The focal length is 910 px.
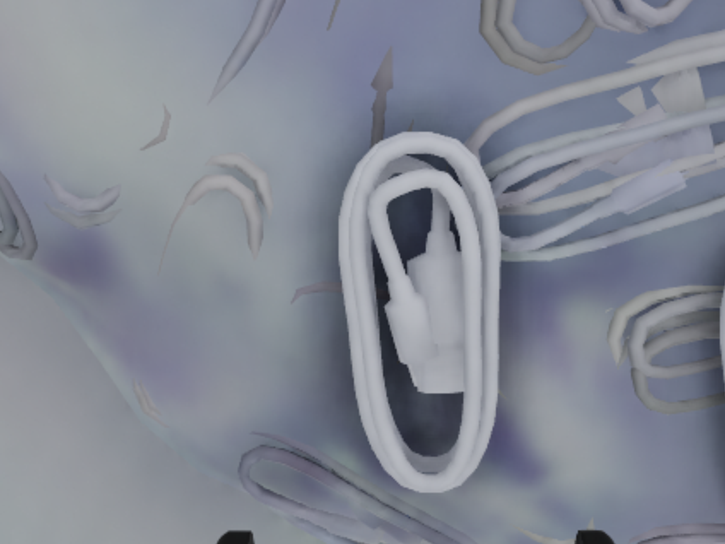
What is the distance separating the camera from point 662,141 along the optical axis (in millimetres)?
165

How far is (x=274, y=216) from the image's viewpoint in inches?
7.03

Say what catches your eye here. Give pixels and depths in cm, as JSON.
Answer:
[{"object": "white cord", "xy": [445, 351], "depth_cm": 17.3}]

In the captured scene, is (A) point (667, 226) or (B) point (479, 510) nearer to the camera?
(A) point (667, 226)

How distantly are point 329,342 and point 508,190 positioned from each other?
0.156 ft

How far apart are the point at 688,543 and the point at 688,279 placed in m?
0.06

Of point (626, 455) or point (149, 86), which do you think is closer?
point (149, 86)

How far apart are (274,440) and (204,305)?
35 mm

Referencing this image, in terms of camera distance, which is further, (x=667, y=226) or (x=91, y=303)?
(x=91, y=303)

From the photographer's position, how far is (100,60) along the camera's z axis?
170mm

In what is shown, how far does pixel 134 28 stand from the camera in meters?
0.17

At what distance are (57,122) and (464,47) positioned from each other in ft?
0.26

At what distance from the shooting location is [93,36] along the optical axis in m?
0.17

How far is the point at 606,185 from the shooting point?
17.0 centimetres

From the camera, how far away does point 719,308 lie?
181mm

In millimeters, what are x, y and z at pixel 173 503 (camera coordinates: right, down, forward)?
(-46, 57, 225)

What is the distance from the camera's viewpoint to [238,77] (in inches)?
6.73

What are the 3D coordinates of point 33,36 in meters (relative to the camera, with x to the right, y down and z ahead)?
(-0.061, -0.044, 0.170)
